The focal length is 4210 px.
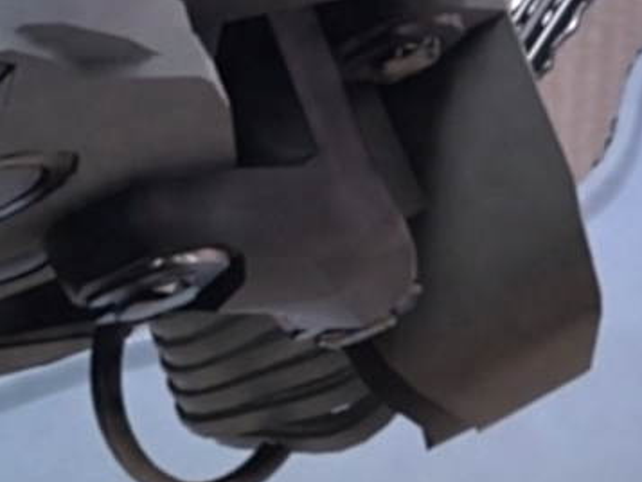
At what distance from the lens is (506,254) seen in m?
0.268

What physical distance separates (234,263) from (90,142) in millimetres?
19

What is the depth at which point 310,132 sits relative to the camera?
0.244 metres

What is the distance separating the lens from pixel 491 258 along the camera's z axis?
0.268 m

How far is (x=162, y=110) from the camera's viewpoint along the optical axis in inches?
8.62

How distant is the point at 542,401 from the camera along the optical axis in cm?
48.7

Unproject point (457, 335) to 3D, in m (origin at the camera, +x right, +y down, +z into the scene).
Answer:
(0.009, 0.006, 0.272)

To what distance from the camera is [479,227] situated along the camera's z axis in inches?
10.55

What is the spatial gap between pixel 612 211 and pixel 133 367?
2.54 inches

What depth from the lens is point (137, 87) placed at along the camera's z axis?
21.3 centimetres

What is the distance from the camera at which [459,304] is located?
270 millimetres

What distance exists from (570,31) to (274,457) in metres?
0.044

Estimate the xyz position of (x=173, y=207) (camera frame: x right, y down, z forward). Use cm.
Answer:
(-0.8, -0.2, 23.0)

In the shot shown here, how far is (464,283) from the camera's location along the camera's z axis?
269 millimetres

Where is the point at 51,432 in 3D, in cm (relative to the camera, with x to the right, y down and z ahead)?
(-3.1, 2.2, 49.0)
